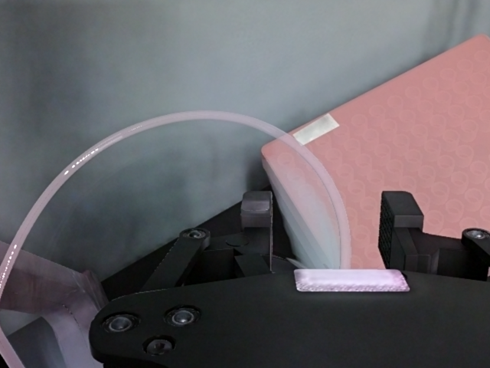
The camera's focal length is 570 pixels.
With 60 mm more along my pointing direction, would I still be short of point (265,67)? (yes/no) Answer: yes
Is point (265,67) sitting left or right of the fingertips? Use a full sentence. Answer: From the hand's current position, point (265,67) is to the left.
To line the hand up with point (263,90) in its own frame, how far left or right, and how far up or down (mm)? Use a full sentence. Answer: To center point (263,90) on the tool axis, the gripper moves 19 mm to the left and 21 mm up.
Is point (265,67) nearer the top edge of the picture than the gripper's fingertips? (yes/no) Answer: Yes.
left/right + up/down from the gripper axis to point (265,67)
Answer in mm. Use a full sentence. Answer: The alignment correction needed for point (265,67) in the tool frame is 18 mm to the left and 31 mm up.
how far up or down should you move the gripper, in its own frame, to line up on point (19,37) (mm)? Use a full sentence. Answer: The TCP, moving up or down in the gripper's frame to center on point (19,37), needs to go 49 mm up.
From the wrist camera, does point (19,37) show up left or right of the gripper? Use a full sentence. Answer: From the hand's current position, point (19,37) is to the left.
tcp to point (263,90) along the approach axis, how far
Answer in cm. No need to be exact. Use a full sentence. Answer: The gripper's remaining advance to be level with point (263,90) is 9 cm.
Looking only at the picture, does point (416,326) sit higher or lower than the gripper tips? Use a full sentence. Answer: Point (416,326) is lower in the picture.
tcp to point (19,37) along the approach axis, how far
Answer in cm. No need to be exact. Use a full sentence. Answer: The along-axis distance from the fingertips to point (19,37) works out to 2 cm.
